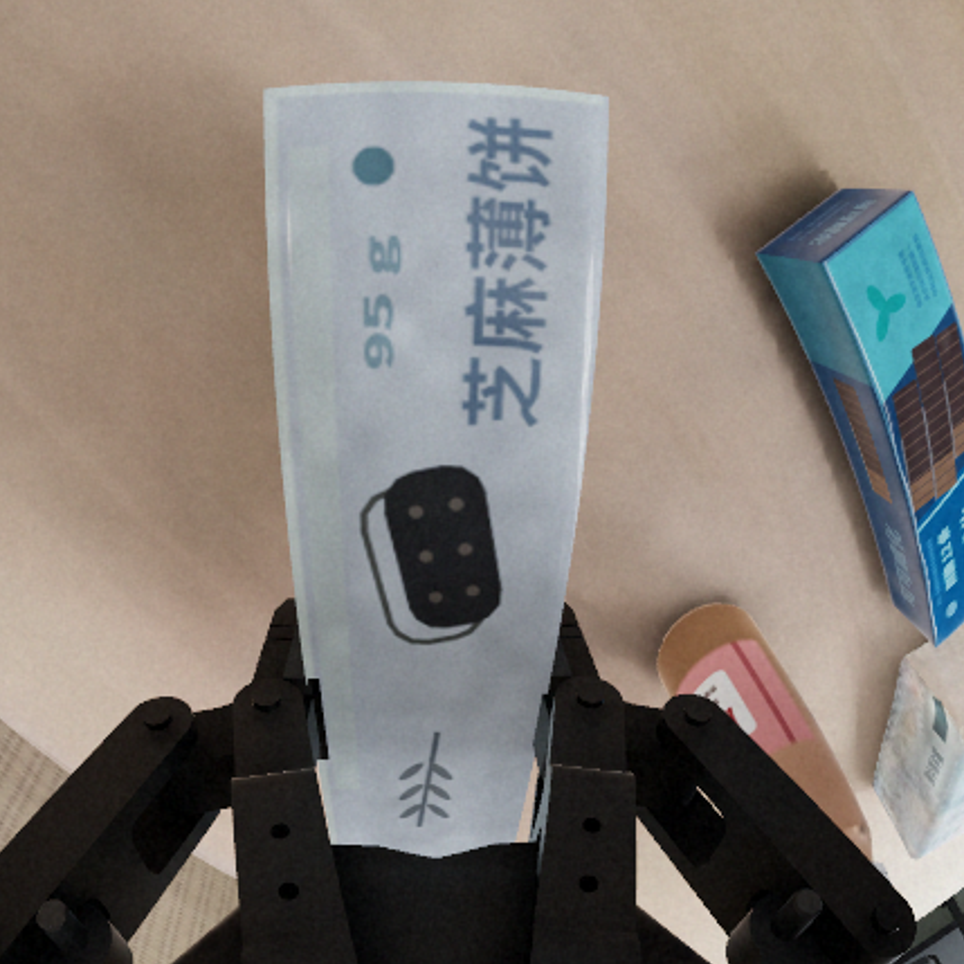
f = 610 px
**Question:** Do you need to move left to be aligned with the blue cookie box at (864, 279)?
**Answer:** No.

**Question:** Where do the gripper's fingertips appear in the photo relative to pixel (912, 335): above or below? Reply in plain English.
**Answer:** In the photo, the gripper's fingertips are below pixel (912, 335).

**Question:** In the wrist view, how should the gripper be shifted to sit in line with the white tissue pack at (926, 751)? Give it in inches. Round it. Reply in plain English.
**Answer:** Translate 12 inches right and 6 inches down.

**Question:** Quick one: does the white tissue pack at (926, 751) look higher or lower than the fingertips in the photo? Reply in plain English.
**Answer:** The white tissue pack at (926, 751) is lower in the photo.

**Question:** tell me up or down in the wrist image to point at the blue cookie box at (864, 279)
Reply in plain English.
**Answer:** Up, in its own frame.

